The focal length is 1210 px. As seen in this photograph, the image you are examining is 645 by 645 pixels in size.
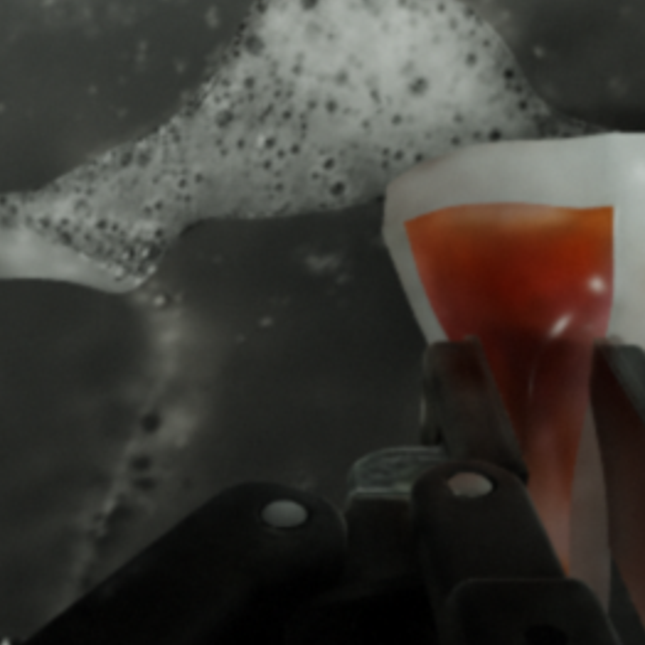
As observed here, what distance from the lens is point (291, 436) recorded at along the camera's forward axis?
0.22 m

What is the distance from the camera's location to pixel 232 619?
0.347 ft

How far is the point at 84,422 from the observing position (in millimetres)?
222

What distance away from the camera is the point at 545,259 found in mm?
170

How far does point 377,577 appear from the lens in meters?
0.12

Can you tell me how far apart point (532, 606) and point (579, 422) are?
0.07m

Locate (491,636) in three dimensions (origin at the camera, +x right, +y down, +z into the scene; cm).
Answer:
(1.3, 2.3, 9.4)

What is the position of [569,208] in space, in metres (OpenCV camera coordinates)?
(0.035, -0.016, 0.169)

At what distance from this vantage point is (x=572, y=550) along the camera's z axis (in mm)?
166

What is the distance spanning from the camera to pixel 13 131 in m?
0.20

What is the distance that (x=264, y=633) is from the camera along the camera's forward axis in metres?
0.12

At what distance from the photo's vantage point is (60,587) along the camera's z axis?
23.5cm

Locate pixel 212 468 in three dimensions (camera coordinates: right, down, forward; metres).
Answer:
(-0.020, 0.026, 0.226)
